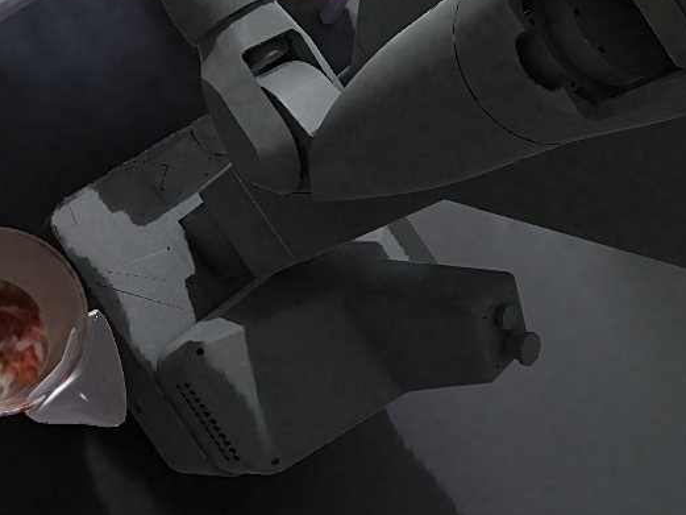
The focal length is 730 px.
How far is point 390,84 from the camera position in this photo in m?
0.49

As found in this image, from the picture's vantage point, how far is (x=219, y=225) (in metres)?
1.07

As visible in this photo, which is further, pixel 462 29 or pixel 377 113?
pixel 377 113

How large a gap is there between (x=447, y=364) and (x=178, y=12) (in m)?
0.53

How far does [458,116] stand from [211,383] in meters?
0.64

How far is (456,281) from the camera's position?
92.4 cm

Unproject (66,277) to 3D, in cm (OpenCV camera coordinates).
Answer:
(-40.5, 3.1, 100.7)

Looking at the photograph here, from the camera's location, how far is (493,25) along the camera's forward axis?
404mm

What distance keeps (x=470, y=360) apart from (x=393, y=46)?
48.7 centimetres

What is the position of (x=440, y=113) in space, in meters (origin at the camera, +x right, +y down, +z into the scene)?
(0.053, -0.087, 0.463)

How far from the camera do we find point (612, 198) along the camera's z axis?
0.62 m

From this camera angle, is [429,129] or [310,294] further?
[310,294]

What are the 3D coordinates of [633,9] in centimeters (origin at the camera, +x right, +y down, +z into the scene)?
(14.0, -12.6, 41.1)

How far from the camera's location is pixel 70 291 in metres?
1.02

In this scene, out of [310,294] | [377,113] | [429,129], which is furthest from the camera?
[310,294]

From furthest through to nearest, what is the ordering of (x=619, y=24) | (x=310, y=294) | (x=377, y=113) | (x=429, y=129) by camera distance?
1. (x=310, y=294)
2. (x=377, y=113)
3. (x=429, y=129)
4. (x=619, y=24)

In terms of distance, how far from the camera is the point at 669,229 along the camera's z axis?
23.83 inches

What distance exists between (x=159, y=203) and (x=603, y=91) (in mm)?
830

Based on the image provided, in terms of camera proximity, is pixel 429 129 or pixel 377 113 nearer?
pixel 429 129

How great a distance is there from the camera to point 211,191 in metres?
0.99

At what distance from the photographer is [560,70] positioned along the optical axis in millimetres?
405

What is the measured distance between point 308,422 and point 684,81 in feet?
2.42

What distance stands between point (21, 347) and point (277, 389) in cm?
40.8
